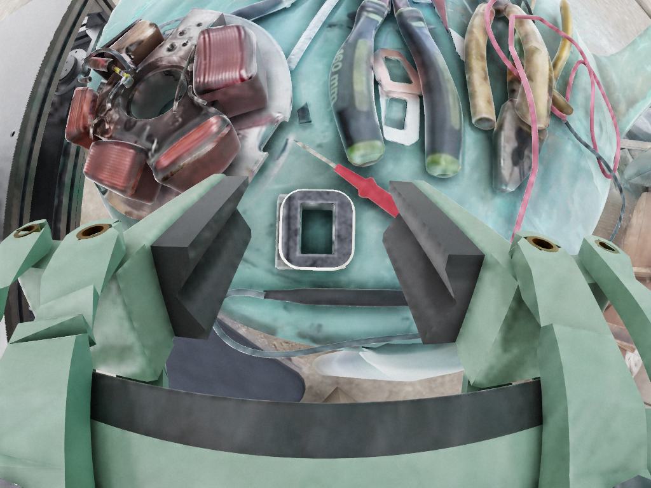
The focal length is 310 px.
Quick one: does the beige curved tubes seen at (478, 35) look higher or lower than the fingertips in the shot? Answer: In the shot, the beige curved tubes seen at (478, 35) appears higher than the fingertips.
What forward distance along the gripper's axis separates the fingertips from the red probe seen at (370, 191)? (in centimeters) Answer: Estimated 3.4 centimeters.
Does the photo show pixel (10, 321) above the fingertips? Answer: No.
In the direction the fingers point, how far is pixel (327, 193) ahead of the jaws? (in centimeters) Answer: 2.6 centimeters more.
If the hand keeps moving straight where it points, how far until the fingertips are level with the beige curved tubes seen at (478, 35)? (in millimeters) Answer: Around 86 millimeters to go.
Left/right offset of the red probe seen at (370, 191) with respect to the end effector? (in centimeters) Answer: 2.3 centimeters right, approximately.
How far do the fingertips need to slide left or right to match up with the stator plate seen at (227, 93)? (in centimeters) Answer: 3.5 centimeters left, more or less.
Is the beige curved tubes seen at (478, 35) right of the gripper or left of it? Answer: Right.
